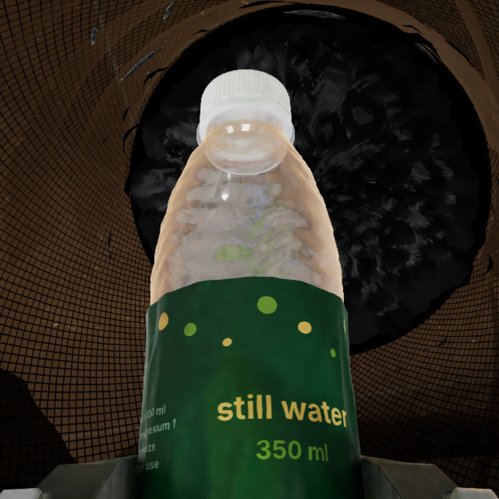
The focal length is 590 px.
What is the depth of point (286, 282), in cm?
14.0
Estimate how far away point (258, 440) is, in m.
0.122
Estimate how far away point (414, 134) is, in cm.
28.8
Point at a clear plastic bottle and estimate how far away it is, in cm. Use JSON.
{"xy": [221, 378], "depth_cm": 12.9}
